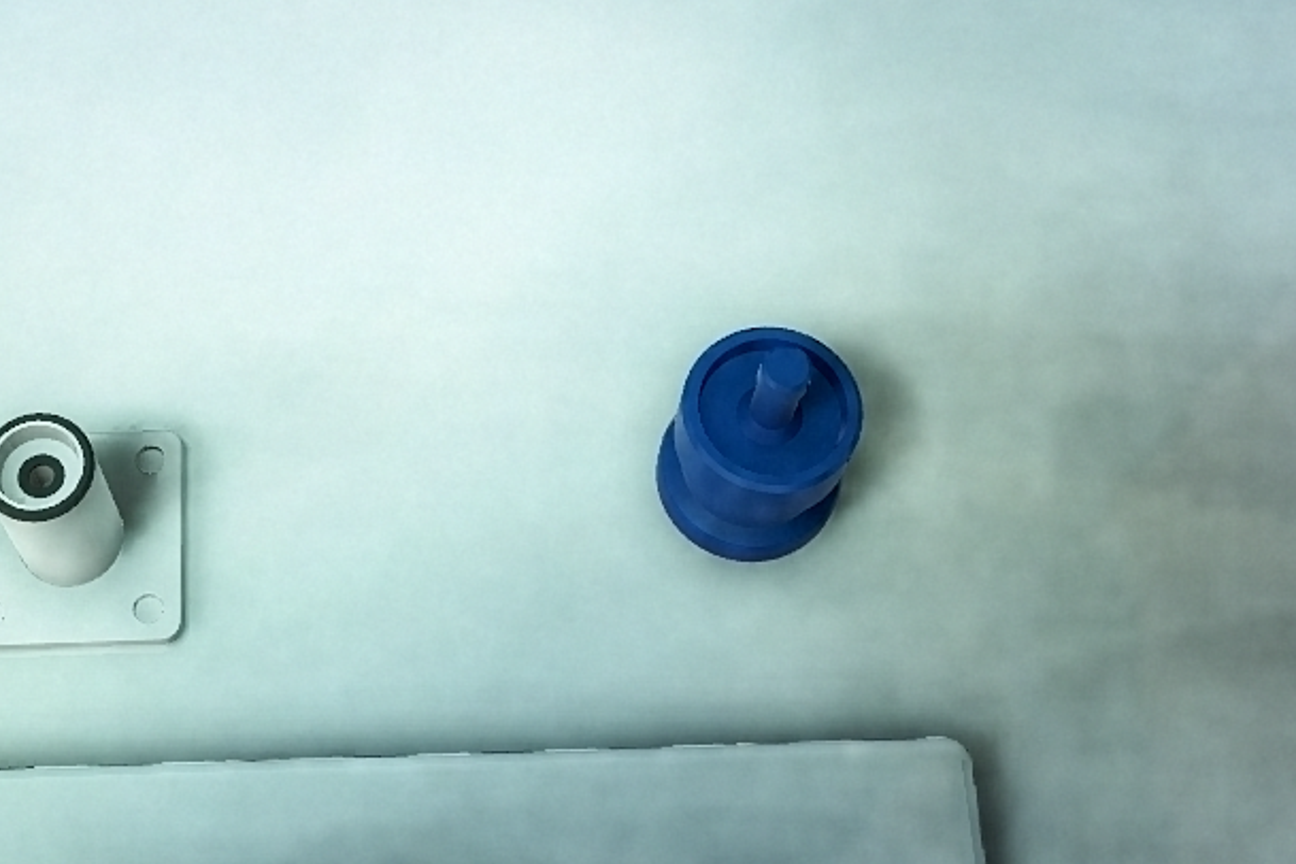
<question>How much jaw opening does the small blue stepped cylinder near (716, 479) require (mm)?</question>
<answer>13mm.</answer>
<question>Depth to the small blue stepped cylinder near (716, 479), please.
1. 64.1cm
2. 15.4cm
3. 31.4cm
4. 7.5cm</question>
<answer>2</answer>
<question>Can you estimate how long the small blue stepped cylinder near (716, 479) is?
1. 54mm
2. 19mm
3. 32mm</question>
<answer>2</answer>
